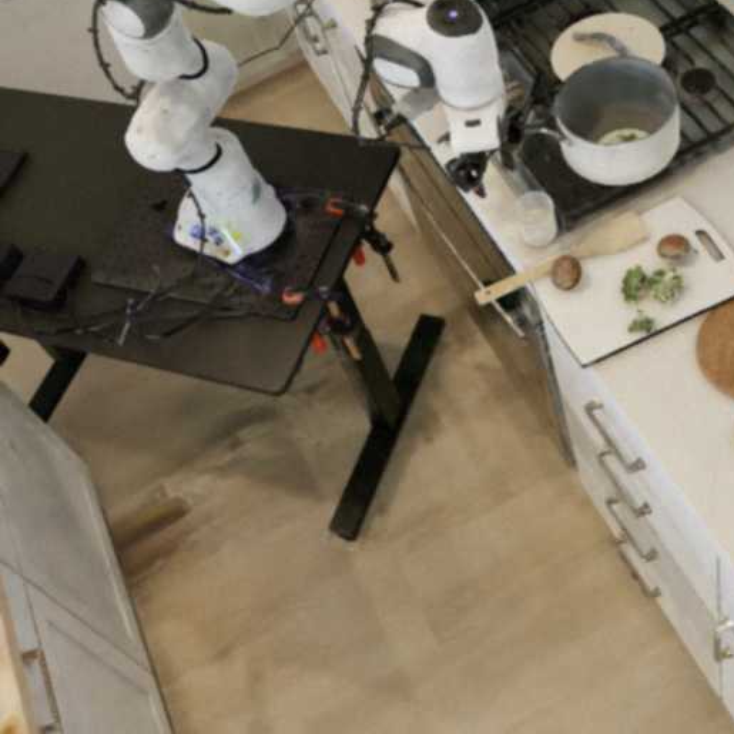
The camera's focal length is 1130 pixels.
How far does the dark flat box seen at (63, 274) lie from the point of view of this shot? 2.2 meters.
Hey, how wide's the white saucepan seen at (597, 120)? 0.2 meters.
